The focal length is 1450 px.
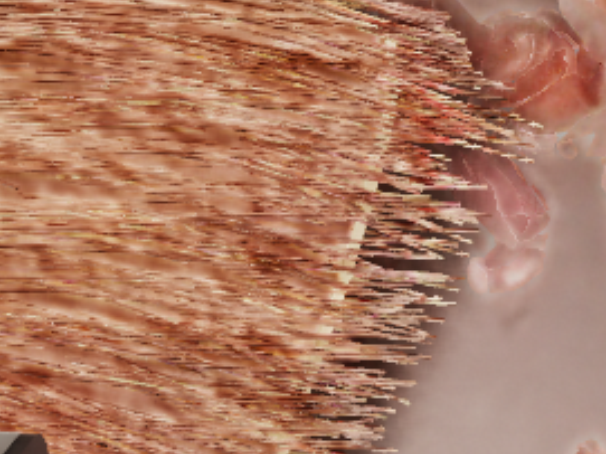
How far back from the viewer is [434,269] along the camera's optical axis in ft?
1.24

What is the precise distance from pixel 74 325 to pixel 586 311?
129 millimetres

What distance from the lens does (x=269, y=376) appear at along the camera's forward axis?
1.209ft

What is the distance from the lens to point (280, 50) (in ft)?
1.14

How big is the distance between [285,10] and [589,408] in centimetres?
12.8

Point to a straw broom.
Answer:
(36, 247)

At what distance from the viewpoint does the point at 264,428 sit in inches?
14.58

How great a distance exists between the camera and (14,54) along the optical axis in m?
0.36

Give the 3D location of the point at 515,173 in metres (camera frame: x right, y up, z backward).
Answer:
(0.054, 0.014, -0.367)

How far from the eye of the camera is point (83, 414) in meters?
0.37

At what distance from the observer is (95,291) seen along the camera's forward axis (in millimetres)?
364

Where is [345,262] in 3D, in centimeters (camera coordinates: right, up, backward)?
(1.1, -0.9, -36.1)

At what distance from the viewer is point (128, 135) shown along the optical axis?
0.35 metres
